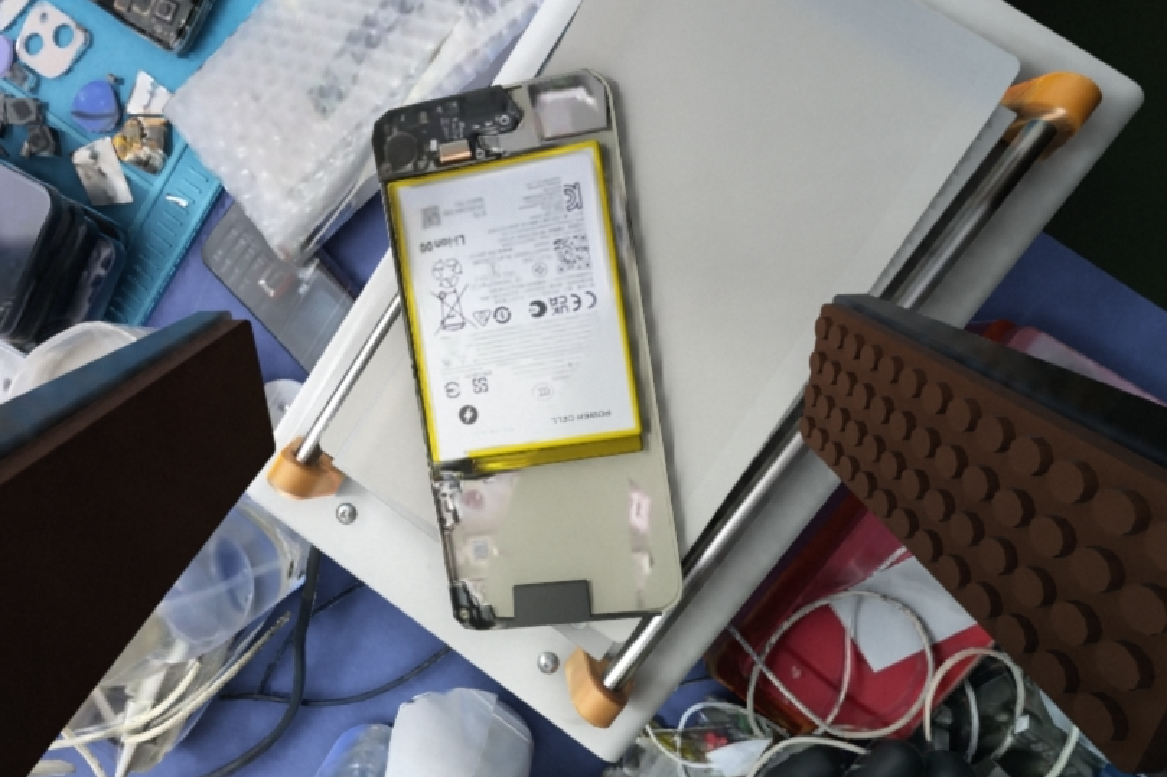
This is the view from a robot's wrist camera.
What's the actual width across the disassembled smartphone at [587, 477]? -> around 7.5 cm
Guess how far the disassembled smartphone at [587, 477] is from the lens. -> around 19.5 cm
How long is the disassembled smartphone at [587, 477] from one end to the other? -> around 16.8 cm
Let me check the distance from the white paper roll at [465, 748] to the disassembled smartphone at [587, 477]. -> around 15.9 cm
